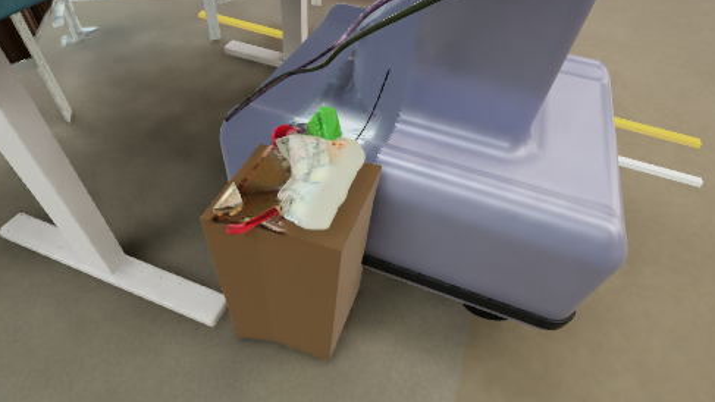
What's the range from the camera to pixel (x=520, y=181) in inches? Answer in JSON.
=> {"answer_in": 27.0}
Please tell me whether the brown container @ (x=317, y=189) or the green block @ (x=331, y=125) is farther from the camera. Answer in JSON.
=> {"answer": "green block"}
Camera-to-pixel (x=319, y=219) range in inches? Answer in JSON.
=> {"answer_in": 20.2}
